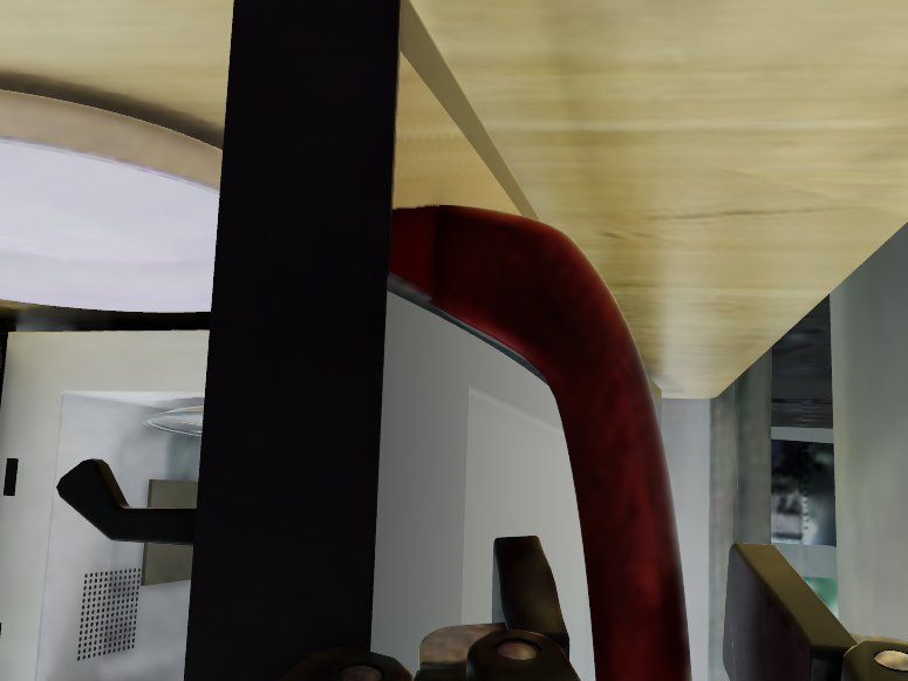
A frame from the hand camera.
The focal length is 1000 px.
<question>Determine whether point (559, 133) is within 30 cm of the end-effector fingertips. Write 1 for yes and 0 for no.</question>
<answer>1</answer>
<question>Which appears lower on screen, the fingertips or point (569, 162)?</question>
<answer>the fingertips</answer>
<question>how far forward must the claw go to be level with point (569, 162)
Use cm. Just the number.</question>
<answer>21.1</answer>
